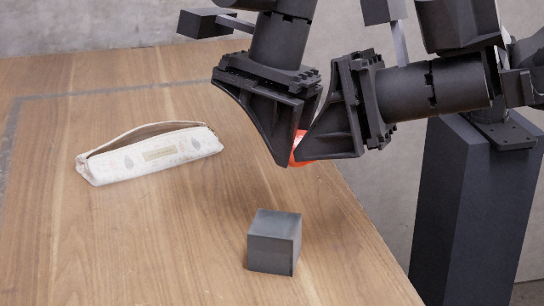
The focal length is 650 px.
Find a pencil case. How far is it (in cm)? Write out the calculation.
Position in the image: (162, 139)
Edge pixels: (75, 169), (213, 130)
Apparent size = √((213 − 75)² + (169 − 130)²) = 143 px
Physical size ≈ 21.2 cm
Distance from the camera = focal length × physical size ÷ apparent size = 650 × 21.2 ÷ 143 = 96.4 cm
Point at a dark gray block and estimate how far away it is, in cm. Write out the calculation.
Position in the image: (267, 240)
Edge pixels: (270, 273), (278, 210)
Apparent size = √((278 − 270)² + (273 − 210)²) = 64 px
Physical size ≈ 7.3 cm
Distance from the camera = focal length × physical size ÷ apparent size = 650 × 7.3 ÷ 64 = 74.1 cm
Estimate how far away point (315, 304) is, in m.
0.694
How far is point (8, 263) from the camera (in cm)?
75.7
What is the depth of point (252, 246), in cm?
72.5
